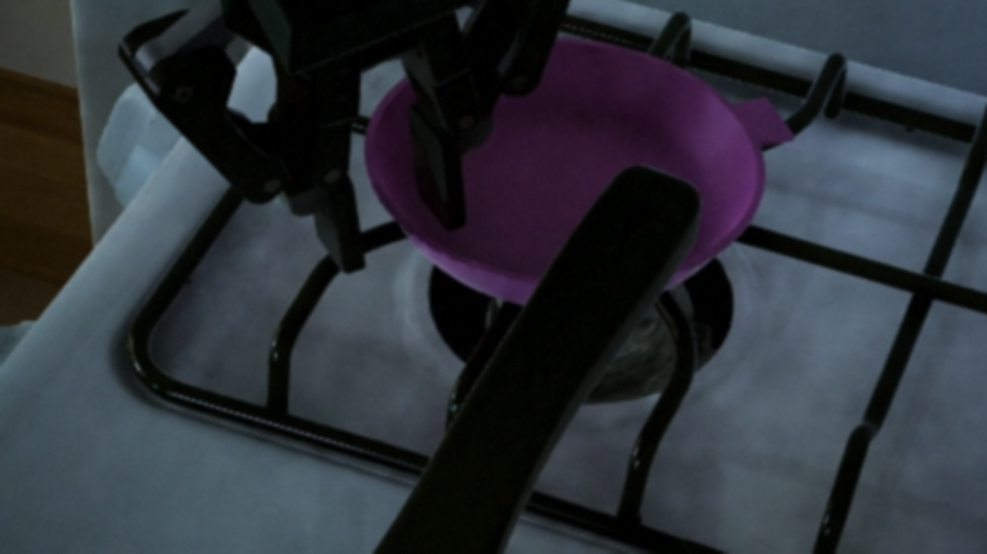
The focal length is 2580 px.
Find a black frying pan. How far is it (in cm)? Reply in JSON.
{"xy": [566, 369], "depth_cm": 65.6}
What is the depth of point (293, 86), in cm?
72.3
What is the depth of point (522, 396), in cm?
65.1
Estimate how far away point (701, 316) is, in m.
0.95
